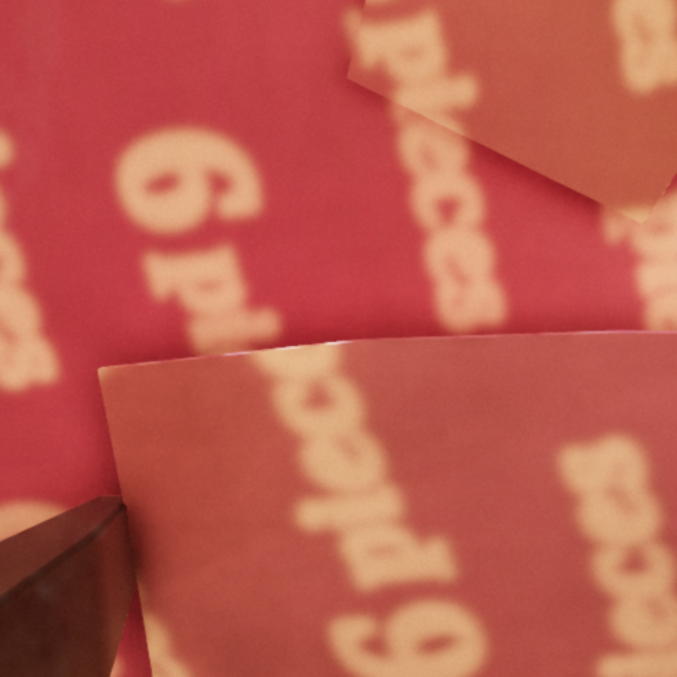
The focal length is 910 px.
In this photo, of the spot at 539,337 and the spot at 568,316, the more distant one is the spot at 568,316.
The spot at 524,436 is at a depth of 10.1 centimeters.
The distance between the lens and the spot at 465,126 is 12.0 centimeters.
The spot at 465,214 lies at roughly 12.3 centimeters from the camera.
Measured from the camera, the spot at 465,184 is 12.3 centimeters away.
In this image, the depth of the spot at 366,672 is roughly 11.1 centimeters.
